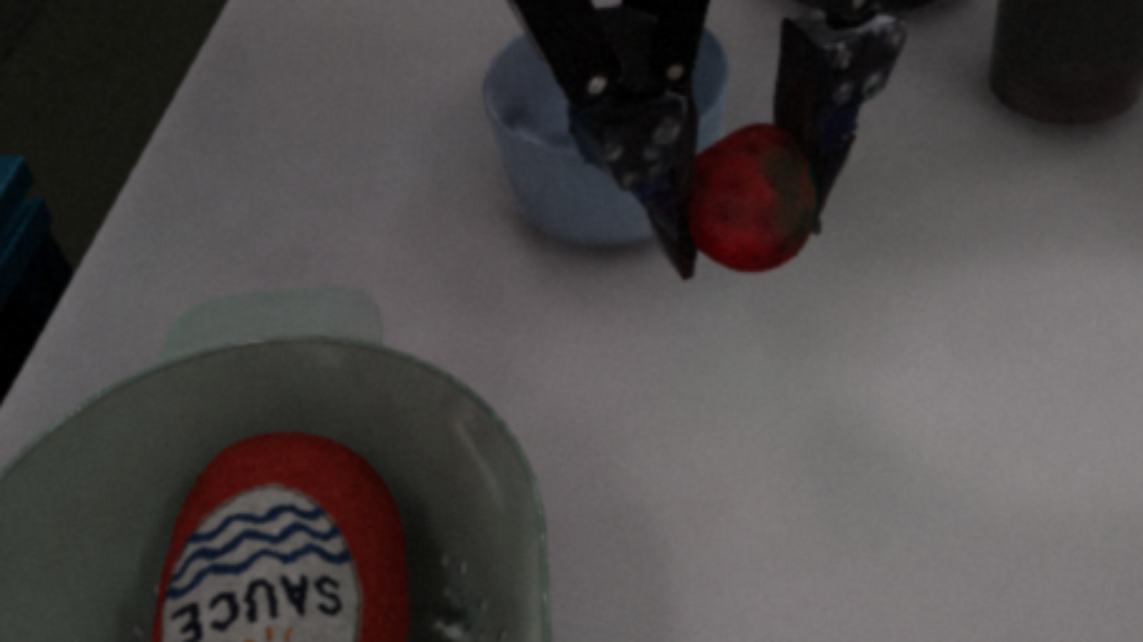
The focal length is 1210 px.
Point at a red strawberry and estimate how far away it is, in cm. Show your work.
Position in the image: (733, 210)
Edges: (752, 123), (752, 271)
Size in pixels = 271 - 123 = 148 px
Actual size ~ 4.3 cm
Distance from the camera = focal length * actual size / size in pixels = 1210 * 4.3 / 148 = 35.2 cm
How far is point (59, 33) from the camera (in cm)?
186.7
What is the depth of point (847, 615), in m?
0.412
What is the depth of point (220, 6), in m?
1.862
